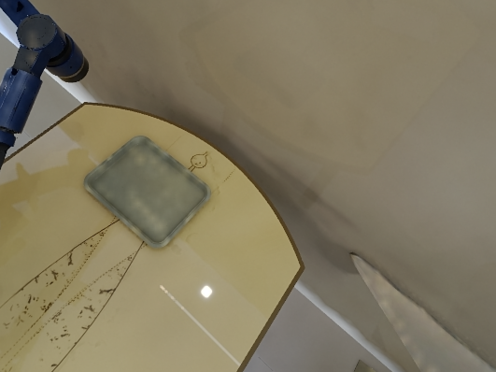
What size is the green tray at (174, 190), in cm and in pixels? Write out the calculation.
True size ≈ 22.9 cm
Opposite edges: (119, 218), (174, 158)
Size in pixels = sqrt((174 - 119)^2 + (218 - 158)^2) = 81 px
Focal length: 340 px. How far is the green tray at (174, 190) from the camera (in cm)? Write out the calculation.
Depth = focal length * true size / size in pixels = 340 * 22.9 / 81 = 96.1 cm
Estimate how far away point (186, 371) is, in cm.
76.4
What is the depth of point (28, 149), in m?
1.000
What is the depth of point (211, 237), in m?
0.930
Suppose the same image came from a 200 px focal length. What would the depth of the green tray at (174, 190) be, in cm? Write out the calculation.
Depth = focal length * true size / size in pixels = 200 * 22.9 / 81 = 56.5 cm
